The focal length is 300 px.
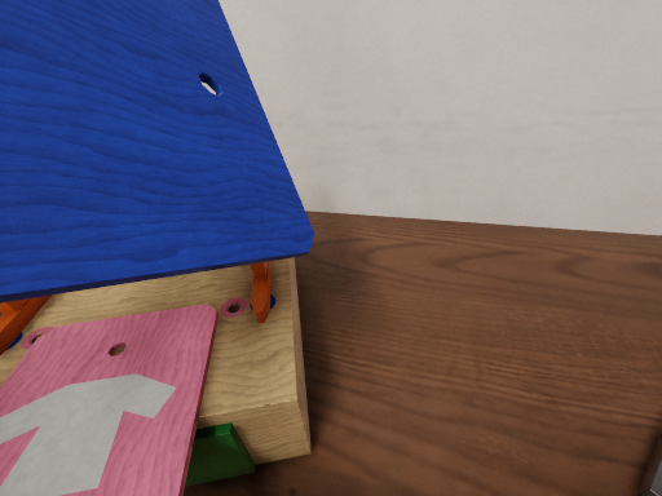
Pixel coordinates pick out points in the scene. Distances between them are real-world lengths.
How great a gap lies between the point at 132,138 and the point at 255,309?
0.463 ft

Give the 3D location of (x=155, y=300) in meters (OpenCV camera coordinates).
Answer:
(-0.142, 0.042, 0.241)

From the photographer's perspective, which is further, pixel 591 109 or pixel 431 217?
pixel 431 217

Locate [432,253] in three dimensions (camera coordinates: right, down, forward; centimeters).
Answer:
(13.5, 0.8, 39.4)

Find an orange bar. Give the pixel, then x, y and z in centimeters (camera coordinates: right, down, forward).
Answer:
(264, 295), at (-5.0, 3.5, 22.1)

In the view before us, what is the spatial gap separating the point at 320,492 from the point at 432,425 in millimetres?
94

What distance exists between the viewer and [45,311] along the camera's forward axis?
0.238 meters

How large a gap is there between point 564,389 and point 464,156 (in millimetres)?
282

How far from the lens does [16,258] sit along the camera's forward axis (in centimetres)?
6.1

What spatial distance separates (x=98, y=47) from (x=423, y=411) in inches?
11.15

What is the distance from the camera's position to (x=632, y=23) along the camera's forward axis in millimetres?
286

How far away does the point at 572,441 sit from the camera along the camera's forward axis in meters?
0.214

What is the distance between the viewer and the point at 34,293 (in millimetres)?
62

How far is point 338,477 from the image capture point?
0.205 metres

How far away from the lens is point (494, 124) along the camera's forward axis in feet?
1.196

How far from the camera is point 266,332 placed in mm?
208

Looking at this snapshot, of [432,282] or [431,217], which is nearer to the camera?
[432,282]
